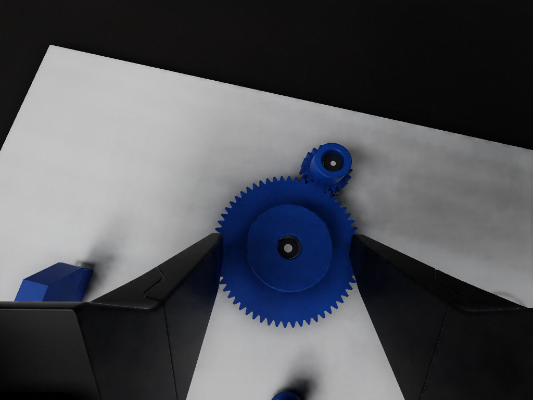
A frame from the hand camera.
left/right + up/down from the gripper axis to the point at (477,115)
[centimetres] Just the number. Count right and up as positive.

10.5, 4.6

left/right + up/down from the gripper axis to the point at (532,159)
[centimetres] Just the number. Use signs: + is right and up.

12.4, 2.7

left/right + up/down from the gripper axis to the point at (24,110)
[centimetres] Just the number. Positive means right and up.

-12.8, 5.0

The point at (477,115) — how far ahead of the fingertips along the approach axis in centimetres? Just the number.

5.7

What is the remaining forward travel for the fingers to reach the point at (532,159) in centimetres? Just the number.

3.7

I need the approach-axis distance from the fingertips to the point at (24,110). [centimetres] Just the number.

4.7

